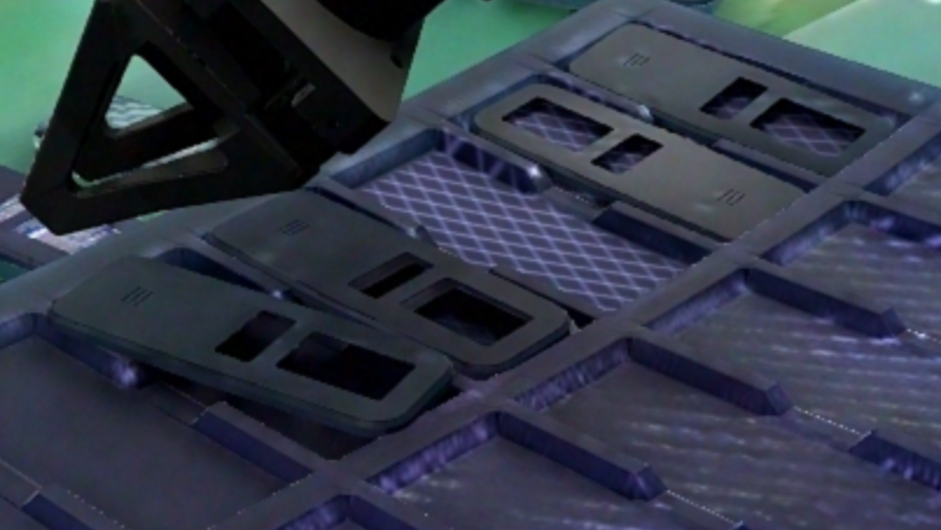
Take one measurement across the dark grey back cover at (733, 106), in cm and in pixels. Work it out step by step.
Real size ≈ 11.0 cm
Opposite edges: (584, 51), (863, 154)
Size in the image = √((863 - 584)² + (154 - 51)²) = 297 px
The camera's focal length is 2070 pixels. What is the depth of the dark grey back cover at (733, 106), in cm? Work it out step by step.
Distance = focal length × real size / size in the image = 2070 × 11.0 / 297 = 76.7 cm
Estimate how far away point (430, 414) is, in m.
0.562
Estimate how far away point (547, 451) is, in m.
0.554
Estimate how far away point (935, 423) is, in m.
0.566
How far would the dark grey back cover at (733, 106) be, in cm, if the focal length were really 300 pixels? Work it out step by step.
Distance = focal length × real size / size in the image = 300 × 11.0 / 297 = 11.1 cm
